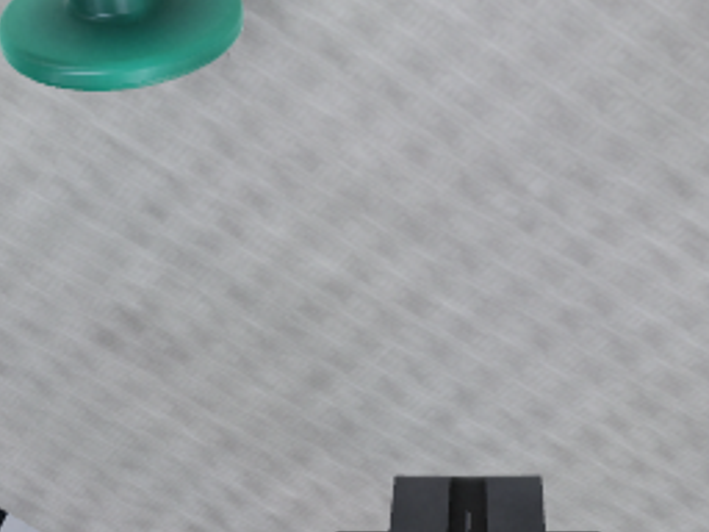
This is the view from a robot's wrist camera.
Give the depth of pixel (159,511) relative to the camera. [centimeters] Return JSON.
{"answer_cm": 41.3}

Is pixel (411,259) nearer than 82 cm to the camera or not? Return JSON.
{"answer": true}

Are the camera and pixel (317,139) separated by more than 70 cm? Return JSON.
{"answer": false}

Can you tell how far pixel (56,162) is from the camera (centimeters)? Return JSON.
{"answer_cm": 34.9}

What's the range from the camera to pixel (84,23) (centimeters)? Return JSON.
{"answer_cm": 28.8}

